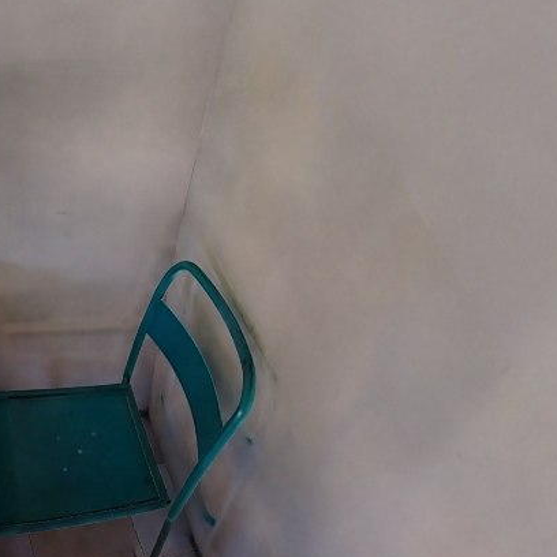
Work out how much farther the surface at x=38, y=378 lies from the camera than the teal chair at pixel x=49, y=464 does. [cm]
35.5 centimetres.
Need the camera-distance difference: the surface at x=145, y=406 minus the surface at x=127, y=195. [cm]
48.9 centimetres.
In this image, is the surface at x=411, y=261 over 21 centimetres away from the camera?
Yep.
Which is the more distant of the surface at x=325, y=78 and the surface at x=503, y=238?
The surface at x=325, y=78.
